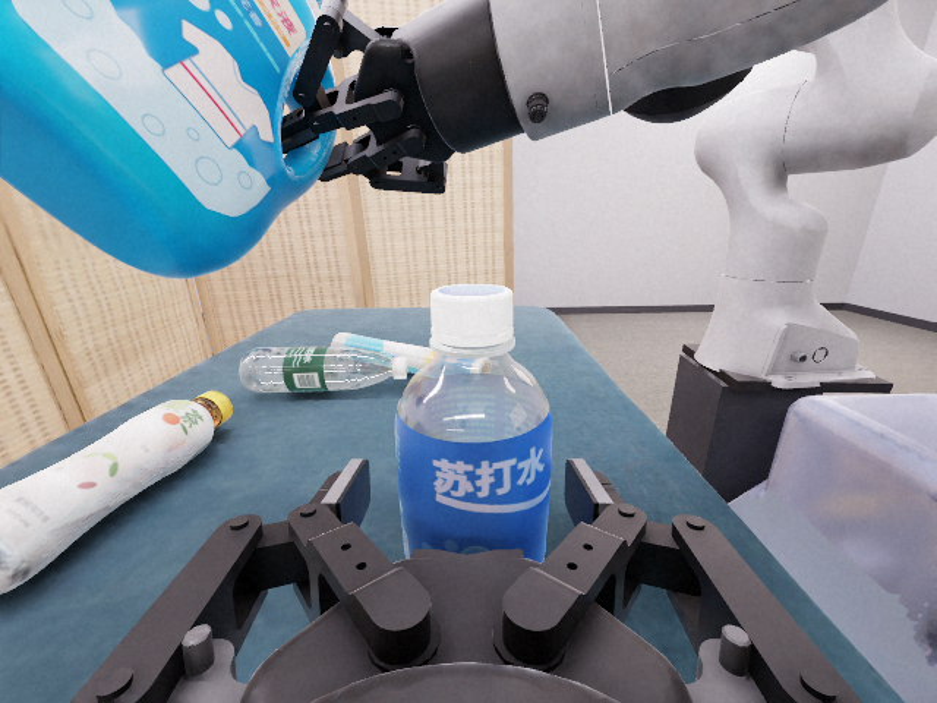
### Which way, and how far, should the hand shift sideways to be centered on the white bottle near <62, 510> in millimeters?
left by 291 millimeters

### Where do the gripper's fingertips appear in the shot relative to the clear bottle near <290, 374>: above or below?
below

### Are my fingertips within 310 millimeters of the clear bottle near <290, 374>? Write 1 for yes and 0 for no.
0

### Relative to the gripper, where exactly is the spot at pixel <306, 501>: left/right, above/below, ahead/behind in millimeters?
left by 143 millimeters, down by 104 millimeters and forward by 152 millimeters

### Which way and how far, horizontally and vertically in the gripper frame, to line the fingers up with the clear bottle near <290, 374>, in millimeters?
left by 242 millimeters and down by 31 millimeters

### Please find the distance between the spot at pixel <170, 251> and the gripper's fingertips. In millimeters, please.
171 millimeters

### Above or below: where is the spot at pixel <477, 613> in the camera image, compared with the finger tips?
below

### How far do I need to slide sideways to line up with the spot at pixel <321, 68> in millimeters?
left by 84 millimeters

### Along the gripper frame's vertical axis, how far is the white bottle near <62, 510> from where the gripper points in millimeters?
down by 74 millimeters

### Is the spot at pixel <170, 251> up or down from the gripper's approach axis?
up

